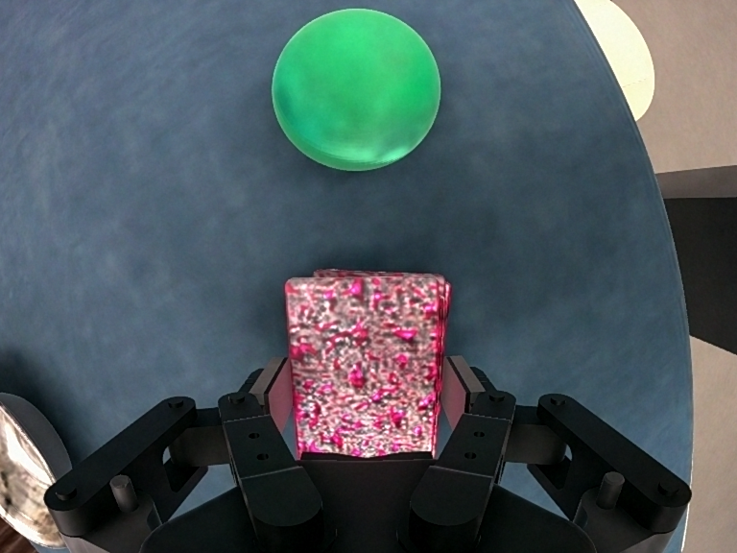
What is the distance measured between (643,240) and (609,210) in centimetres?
3.0

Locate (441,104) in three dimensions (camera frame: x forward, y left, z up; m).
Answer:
(0.164, -0.034, 0.080)

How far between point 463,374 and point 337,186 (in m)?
0.098

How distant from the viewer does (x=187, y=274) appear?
0.573 ft

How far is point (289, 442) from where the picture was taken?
188mm

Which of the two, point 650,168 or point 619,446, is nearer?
point 619,446

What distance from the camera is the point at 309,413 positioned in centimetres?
15.1

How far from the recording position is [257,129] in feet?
0.542

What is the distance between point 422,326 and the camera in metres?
0.146

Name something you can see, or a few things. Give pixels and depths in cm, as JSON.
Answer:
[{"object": "green ball", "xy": [336, 103], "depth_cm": 10.8}]

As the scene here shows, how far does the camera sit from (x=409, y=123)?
0.118 m

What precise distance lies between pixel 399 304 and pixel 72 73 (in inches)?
8.98

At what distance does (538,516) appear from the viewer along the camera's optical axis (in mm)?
57

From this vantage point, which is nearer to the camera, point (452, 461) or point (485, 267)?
point (452, 461)

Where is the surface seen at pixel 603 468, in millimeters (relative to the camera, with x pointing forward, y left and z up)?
(69, -54, -44)

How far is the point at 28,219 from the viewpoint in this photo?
0.552 ft

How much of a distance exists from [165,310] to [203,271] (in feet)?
0.103

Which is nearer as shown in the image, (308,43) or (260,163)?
(308,43)
